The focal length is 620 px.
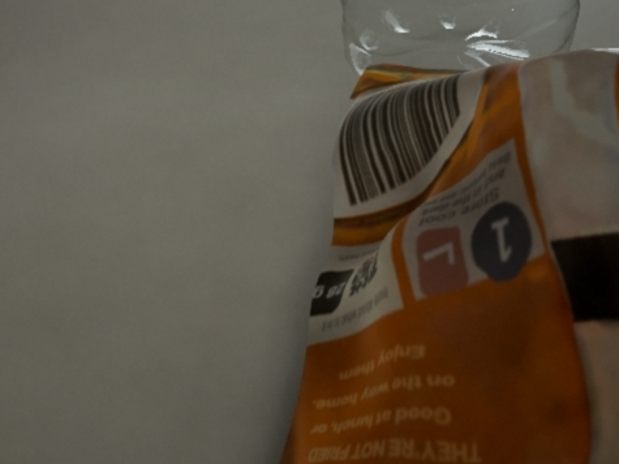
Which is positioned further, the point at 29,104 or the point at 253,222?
the point at 29,104

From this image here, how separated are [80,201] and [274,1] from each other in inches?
4.61

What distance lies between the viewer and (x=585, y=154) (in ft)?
0.25

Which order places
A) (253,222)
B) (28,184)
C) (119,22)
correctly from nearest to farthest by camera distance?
1. (253,222)
2. (28,184)
3. (119,22)

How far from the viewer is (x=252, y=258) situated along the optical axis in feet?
0.47

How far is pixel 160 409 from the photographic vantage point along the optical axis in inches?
4.66

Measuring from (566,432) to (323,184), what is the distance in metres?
0.10

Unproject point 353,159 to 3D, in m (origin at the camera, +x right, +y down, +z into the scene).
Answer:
(0.008, -0.013, 0.116)

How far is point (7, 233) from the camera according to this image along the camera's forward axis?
160 millimetres

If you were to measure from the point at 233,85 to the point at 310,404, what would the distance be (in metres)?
0.13

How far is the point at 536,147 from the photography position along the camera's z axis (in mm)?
80

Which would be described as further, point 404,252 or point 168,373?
point 168,373

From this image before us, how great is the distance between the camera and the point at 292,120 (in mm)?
180

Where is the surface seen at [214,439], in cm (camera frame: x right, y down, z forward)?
(-1.7, 3.8, 11.3)

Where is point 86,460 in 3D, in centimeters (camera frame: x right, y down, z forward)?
(-4.1, 4.2, 11.3)

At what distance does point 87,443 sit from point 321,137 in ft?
0.32

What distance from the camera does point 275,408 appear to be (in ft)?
0.38

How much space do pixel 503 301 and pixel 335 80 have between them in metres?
0.13

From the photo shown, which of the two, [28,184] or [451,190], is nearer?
[451,190]

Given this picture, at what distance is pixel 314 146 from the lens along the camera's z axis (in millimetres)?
170

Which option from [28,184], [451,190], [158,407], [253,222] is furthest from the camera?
[28,184]

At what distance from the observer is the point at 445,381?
0.08m

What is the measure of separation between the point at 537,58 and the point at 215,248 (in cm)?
8.5
